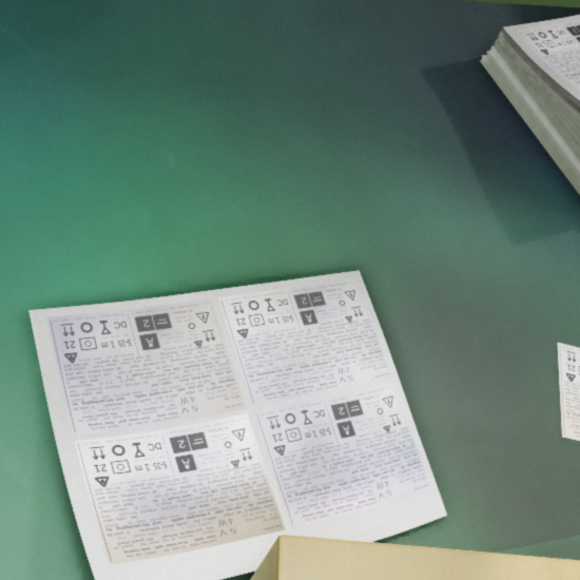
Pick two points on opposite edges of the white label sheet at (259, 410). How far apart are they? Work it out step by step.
True span: about 17.3 cm
Edges: (60, 461), (398, 376)
Span in the image = sqrt((398 - 60)^2 + (461 - 376)^2) = 349 px
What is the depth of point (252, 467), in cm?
39.4
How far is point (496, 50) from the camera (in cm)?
58.3
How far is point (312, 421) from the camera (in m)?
0.414
